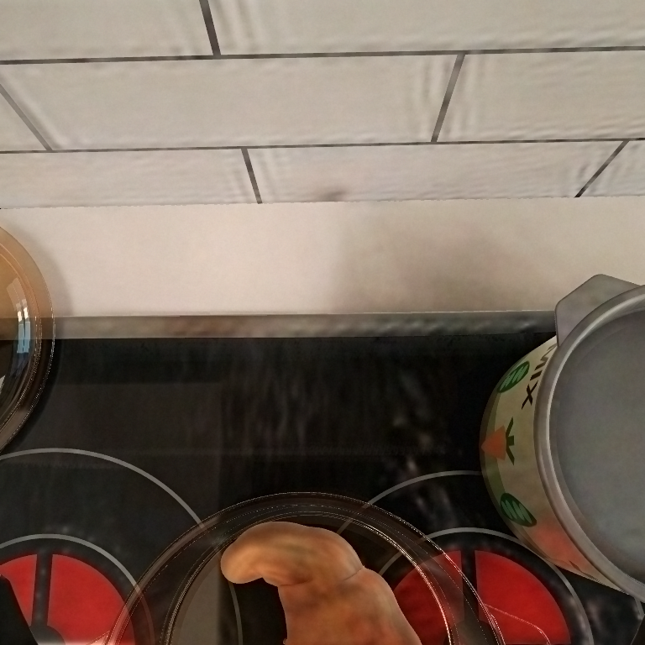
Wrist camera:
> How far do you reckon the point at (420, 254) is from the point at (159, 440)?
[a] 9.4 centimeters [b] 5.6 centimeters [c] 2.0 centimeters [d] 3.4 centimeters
[a] 9.4 centimeters
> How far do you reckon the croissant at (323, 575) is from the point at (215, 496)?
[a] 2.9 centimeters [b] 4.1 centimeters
[b] 4.1 centimeters
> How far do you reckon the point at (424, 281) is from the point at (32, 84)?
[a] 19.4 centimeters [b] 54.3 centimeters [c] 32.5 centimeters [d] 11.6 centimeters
[d] 11.6 centimeters
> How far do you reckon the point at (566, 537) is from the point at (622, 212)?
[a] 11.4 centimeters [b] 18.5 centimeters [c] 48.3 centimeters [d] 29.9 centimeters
[a] 11.4 centimeters
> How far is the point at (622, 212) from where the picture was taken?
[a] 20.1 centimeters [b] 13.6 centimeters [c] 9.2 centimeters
[a] 20.1 centimeters
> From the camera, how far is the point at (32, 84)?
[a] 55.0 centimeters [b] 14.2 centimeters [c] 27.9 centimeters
[b] 14.2 centimeters
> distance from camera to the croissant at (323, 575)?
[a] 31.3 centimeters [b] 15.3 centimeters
[b] 15.3 centimeters
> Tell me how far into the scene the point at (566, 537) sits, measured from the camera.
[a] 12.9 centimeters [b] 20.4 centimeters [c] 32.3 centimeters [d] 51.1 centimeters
[a] 12.9 centimeters
